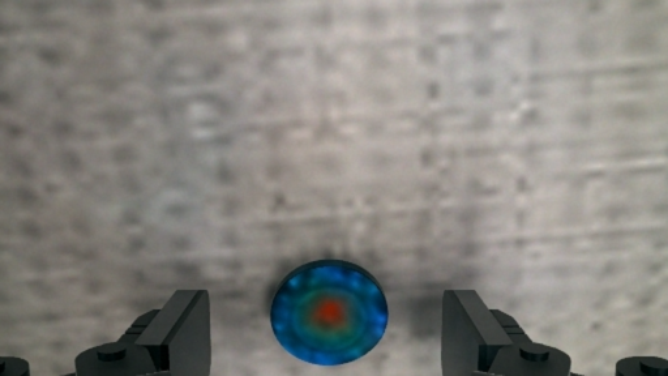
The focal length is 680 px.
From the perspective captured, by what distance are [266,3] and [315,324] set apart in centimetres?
7.5

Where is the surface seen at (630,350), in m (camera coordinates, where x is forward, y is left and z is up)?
(0.176, -0.077, -0.042)

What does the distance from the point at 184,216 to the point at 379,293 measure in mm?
49

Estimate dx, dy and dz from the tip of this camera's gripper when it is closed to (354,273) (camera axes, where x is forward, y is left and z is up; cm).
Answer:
(-0.2, -0.7, 1.4)

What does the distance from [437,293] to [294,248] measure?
38 mm

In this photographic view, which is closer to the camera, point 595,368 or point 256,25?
point 256,25

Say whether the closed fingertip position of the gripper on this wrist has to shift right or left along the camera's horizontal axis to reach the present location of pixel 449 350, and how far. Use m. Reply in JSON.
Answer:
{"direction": "right", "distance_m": 0.028}

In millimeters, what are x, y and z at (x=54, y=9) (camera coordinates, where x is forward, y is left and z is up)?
(139, 57, 37)

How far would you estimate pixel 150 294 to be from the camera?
6.53 inches

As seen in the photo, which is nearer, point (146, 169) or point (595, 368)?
point (146, 169)

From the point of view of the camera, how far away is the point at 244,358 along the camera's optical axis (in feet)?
0.57

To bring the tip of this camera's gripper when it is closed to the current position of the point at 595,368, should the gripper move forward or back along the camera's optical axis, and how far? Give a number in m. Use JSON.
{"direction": "forward", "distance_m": 0.019}

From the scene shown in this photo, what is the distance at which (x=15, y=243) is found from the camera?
0.16 meters

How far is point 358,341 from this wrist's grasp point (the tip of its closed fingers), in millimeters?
10

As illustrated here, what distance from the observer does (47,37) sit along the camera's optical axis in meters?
0.14

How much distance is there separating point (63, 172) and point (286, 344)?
0.07m

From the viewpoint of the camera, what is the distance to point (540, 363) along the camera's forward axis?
0.11m

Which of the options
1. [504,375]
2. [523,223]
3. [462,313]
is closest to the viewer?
[504,375]

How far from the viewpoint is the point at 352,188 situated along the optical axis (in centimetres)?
15.7

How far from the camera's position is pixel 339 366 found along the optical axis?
6.92 inches

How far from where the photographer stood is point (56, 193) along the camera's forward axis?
15.5 cm

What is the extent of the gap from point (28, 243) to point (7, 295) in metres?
0.02

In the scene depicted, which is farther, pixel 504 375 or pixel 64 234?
pixel 64 234

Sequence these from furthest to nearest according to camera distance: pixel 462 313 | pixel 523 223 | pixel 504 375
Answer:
pixel 523 223 > pixel 462 313 > pixel 504 375

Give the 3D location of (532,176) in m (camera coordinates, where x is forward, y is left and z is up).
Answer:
(0.157, -0.046, 0.003)

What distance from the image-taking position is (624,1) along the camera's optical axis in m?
0.14
